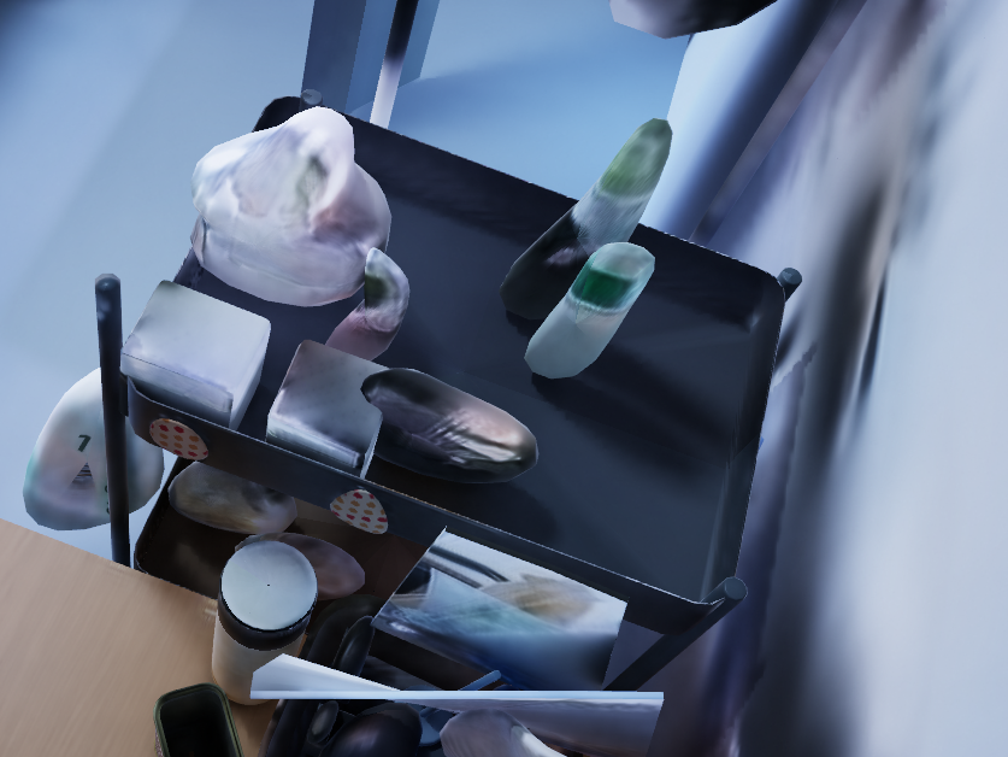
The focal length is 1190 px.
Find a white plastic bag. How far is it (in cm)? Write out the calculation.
Position in the image: (284, 228)
Edge pixels: (196, 256), (378, 183)
Size in pixels = √((378 - 196)² + (256 - 183)²) = 196 px
Actual size ≈ 13.7 cm
Depth = focal length · actual size / size in pixels = 1190 · 13.7 / 196 = 83.2 cm
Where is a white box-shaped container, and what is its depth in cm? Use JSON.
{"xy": [218, 369], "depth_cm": 77.4}
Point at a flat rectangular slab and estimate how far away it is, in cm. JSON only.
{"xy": [550, 611], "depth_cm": 74.3}
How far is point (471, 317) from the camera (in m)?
0.930
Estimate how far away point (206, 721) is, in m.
0.962
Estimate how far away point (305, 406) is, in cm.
77.9
